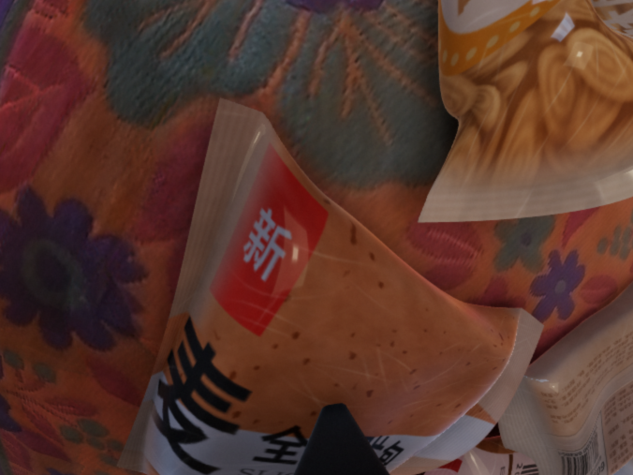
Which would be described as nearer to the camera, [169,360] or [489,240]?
[169,360]

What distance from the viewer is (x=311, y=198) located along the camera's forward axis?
0.210 ft

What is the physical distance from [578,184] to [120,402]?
0.152 metres

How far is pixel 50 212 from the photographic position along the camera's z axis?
80 mm

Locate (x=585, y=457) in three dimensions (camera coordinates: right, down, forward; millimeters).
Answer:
(127, 102, 112)

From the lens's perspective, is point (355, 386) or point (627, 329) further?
point (627, 329)

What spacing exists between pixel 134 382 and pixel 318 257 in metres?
0.085

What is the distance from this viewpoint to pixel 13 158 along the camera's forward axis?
0.073 m

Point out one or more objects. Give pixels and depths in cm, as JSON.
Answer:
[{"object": "sliced bread pack", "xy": [412, 375], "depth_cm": 8.0}, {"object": "beige snack pack", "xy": [591, 371], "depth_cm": 11.7}]

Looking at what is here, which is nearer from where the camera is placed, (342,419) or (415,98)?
(342,419)

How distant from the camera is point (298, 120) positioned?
0.086 meters

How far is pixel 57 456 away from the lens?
0.111m

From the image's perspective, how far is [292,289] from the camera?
0.063 metres

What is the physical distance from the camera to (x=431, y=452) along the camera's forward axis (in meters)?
0.115

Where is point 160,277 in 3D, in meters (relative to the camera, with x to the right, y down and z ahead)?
(-0.044, 0.011, 0.094)

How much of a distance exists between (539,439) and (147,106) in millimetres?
199

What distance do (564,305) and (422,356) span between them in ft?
0.320

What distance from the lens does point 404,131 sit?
0.093m
